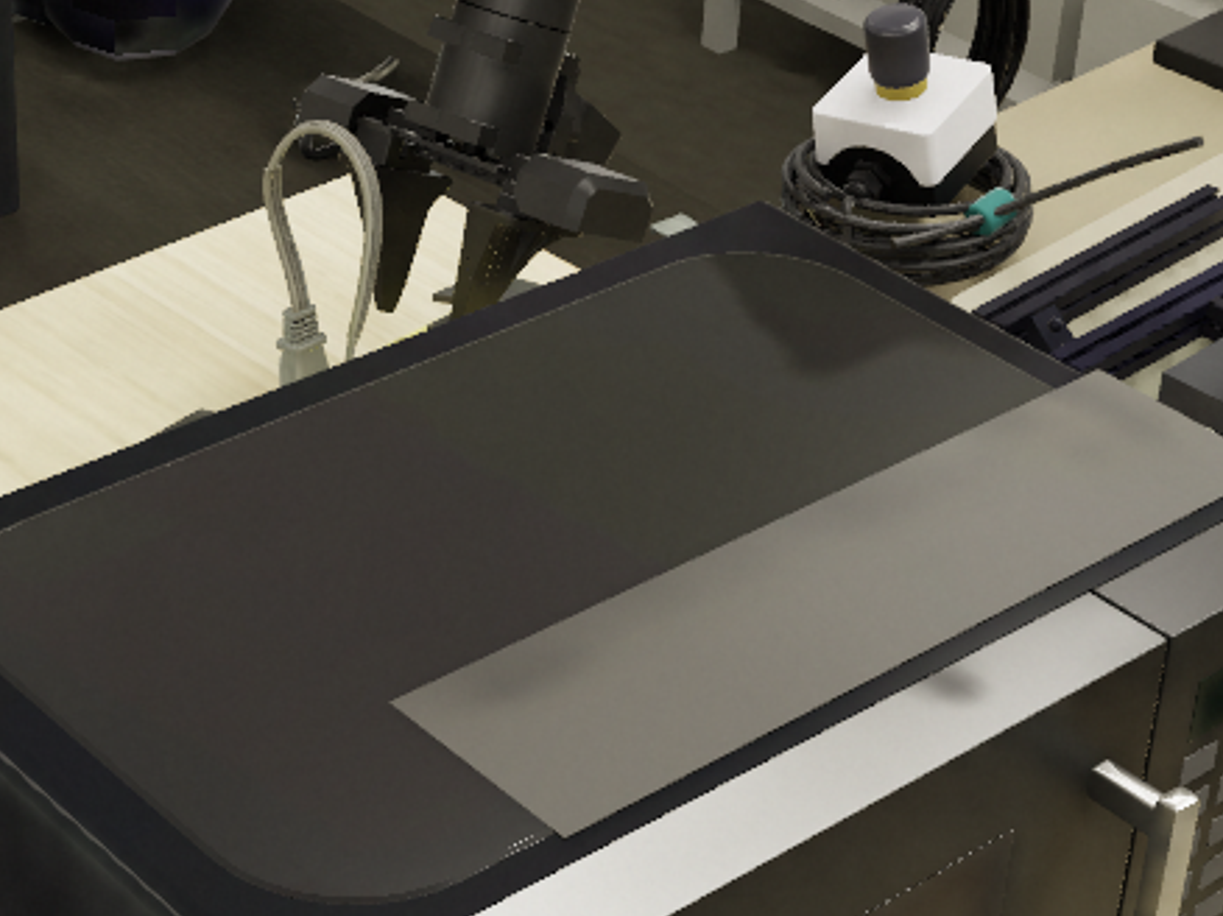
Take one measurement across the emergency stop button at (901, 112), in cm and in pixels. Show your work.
Actual size ≈ 9.3 cm
Edge pixels: (843, 78), (986, 161)
Size in pixels = √((986 − 843)² + (161 − 78)²) = 165 px
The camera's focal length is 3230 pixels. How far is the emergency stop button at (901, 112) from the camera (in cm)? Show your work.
Depth = focal length × actual size ÷ size in pixels = 3230 × 9.3 ÷ 165 = 182.1 cm
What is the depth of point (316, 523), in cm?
107.3
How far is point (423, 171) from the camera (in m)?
1.581
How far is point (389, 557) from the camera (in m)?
1.057
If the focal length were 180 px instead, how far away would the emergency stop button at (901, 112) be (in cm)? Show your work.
Depth = focal length × actual size ÷ size in pixels = 180 × 9.3 ÷ 165 = 10.1 cm
